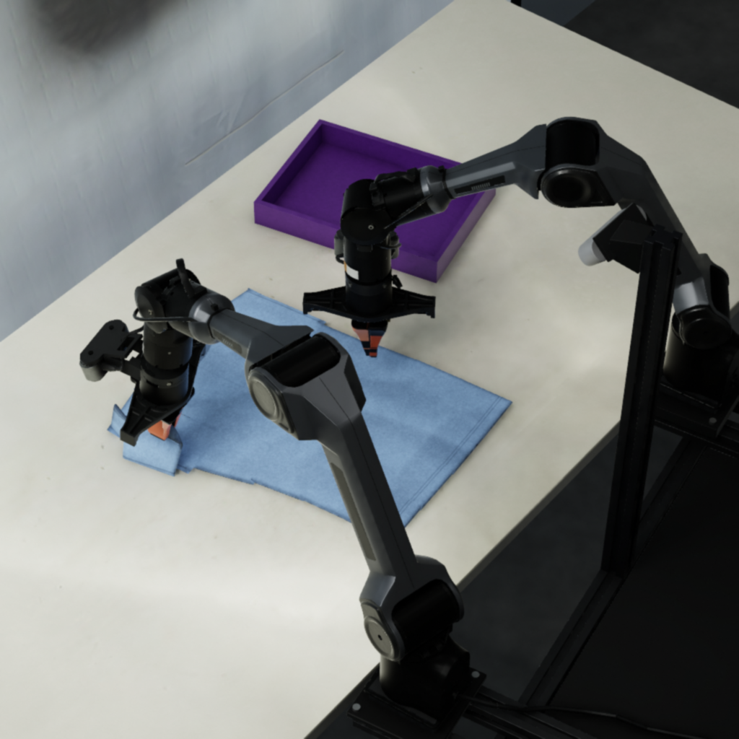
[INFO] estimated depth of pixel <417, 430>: 2.6 meters.
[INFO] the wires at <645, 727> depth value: 2.3 meters.
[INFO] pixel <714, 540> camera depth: 2.5 meters.
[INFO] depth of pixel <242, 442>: 2.6 meters.
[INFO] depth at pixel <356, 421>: 2.1 meters.
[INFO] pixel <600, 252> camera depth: 2.1 meters.
